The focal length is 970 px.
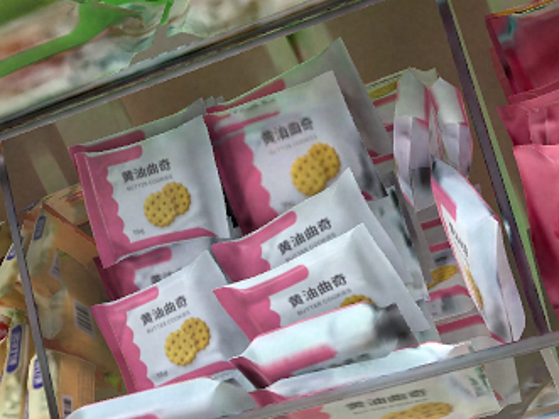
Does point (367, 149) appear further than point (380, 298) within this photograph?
Yes

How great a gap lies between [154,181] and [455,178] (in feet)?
0.46

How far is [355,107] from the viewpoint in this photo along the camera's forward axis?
44.1 cm

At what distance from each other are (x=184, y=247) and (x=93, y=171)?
0.06 m

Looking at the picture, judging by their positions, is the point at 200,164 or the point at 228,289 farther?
the point at 200,164

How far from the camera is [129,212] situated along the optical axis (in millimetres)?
458

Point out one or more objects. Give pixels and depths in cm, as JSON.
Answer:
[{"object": "butter cookie packet", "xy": [291, 348], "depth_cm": 38.6}]

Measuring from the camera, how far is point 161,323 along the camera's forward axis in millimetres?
445

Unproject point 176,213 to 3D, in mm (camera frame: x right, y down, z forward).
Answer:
(-48, 2, 448)

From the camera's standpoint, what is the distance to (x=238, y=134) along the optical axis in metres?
0.45

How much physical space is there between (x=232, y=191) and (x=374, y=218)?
0.07m

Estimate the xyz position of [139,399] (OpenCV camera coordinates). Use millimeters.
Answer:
(-57, 78, 394)

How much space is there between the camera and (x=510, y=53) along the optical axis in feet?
1.40

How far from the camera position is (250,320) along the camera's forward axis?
42.0 cm

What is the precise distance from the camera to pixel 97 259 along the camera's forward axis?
48.8 centimetres

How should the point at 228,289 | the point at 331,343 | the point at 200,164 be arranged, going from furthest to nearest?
the point at 200,164
the point at 228,289
the point at 331,343

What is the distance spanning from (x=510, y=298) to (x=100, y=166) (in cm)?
20.3

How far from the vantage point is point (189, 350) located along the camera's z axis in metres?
0.44
